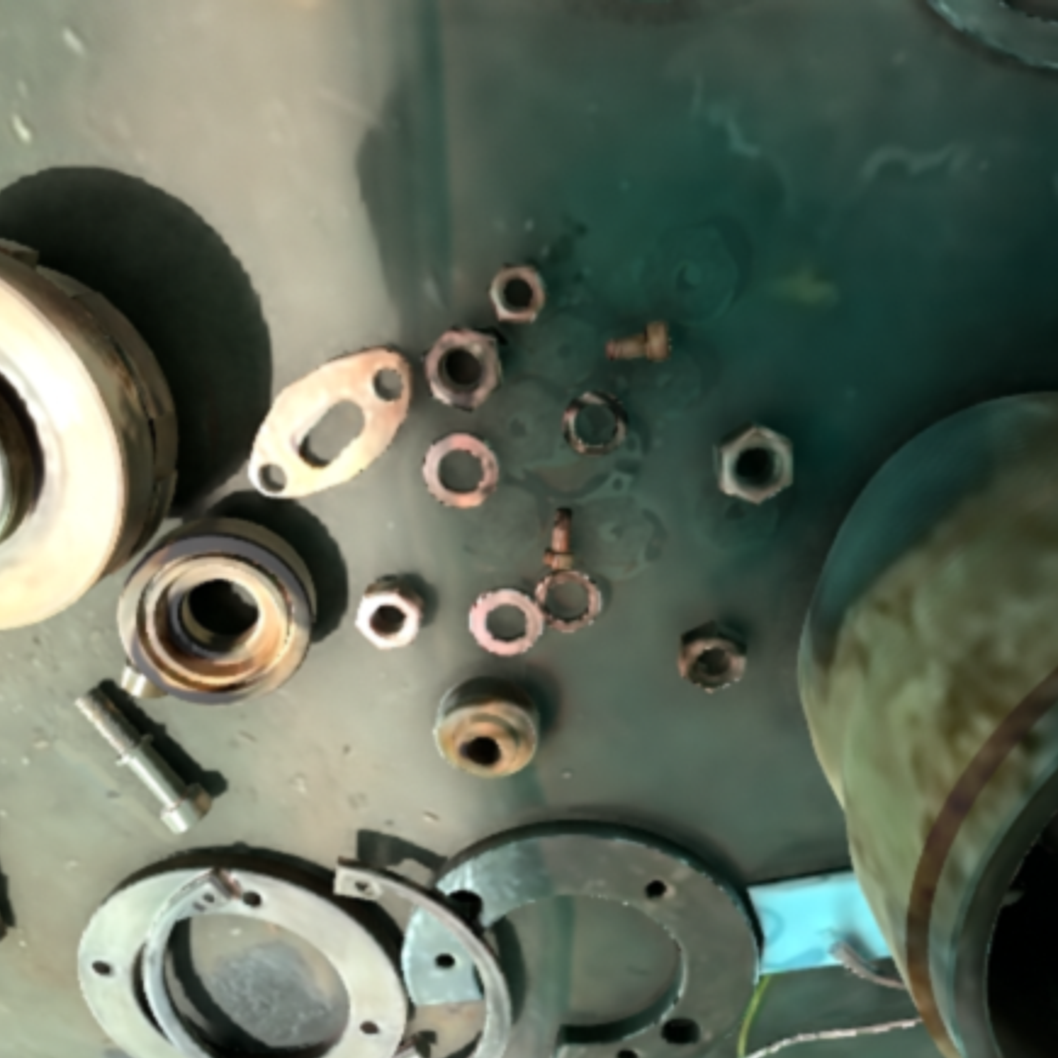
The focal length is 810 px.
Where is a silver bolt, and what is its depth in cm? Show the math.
Position in the image: (181, 813)
Endpoints: (78, 699), (199, 820)
Size in pixels = √((199 − 78)² + (820 − 699)²) = 171 px
True size ≈ 3.6 cm
Distance from the camera = focal length × true size ÷ size in pixels = 810 × 3.6 ÷ 171 = 17.1 cm
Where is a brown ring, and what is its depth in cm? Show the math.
Position in the image: (193, 650)
Endpoints: (119, 611), (315, 611)
Size in pixels = 315 − 119 = 196 px
True size ≈ 3.4 cm
Distance from the camera = focal length × true size ÷ size in pixels = 810 × 3.4 ÷ 196 = 14.1 cm
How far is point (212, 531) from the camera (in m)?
0.141
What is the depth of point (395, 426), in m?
0.141
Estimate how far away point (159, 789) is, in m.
0.171
